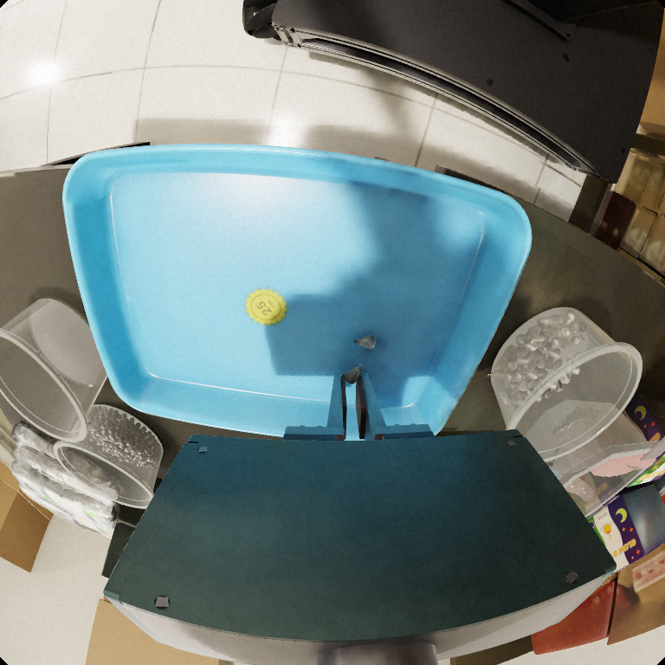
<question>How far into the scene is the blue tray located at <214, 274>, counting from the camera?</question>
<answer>18.0 cm</answer>
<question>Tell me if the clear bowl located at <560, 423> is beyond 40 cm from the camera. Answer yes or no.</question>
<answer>no</answer>
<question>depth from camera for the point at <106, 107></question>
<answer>46.7 cm</answer>
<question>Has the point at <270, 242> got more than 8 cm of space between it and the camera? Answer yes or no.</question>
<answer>yes</answer>
